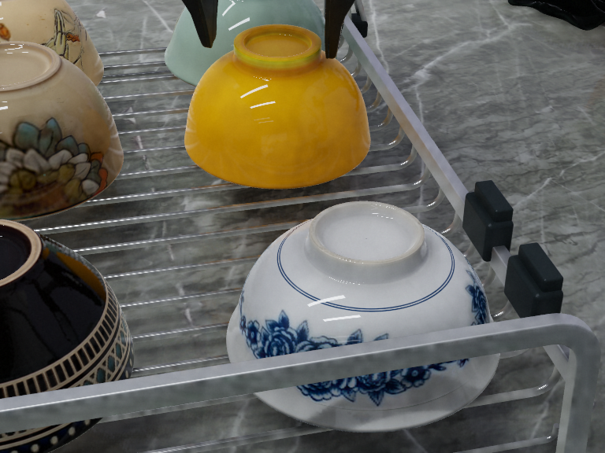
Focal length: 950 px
Prompt: I'm trying to figure out how much farther back the spot at (528, 109) is than the silver dish rack at (129, 400). Any idea?
Response: approx. 38.5 centimetres

Prompt: From where this photo was taken, how far away is the spot at (180, 232)?
Response: approx. 57.1 centimetres

Prompt: Which one's further back, the yellow bowl at (315, 125) or the spot at (1, 387)?
Response: the yellow bowl at (315, 125)

Prompt: What depth does the camera see the spot at (458, 381) at?
Response: approx. 38.3 centimetres

Prompt: Which of the spot at (584, 171) and the spot at (327, 16) is at the greater distance from the camera?
Response: the spot at (584, 171)

Prompt: what is distance of the spot at (96, 53) to the camera
Response: approx. 63.5 centimetres

Prompt: Distance of the silver dish rack at (129, 400) relative to the spot at (528, 109)?
Response: approx. 47.1 centimetres

Prompt: The yellow bowl at (315, 125) is how far from the spot at (180, 232)?
Response: approx. 11.2 centimetres

